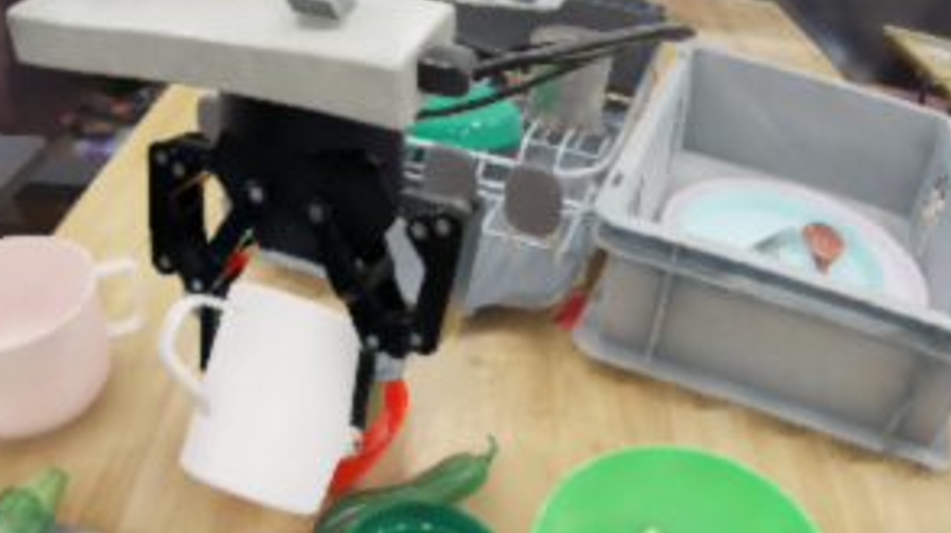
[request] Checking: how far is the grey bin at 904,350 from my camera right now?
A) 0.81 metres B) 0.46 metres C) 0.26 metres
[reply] B
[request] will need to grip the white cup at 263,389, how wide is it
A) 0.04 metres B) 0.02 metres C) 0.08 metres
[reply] C
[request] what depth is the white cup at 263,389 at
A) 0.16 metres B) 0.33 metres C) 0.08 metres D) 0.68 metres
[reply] B
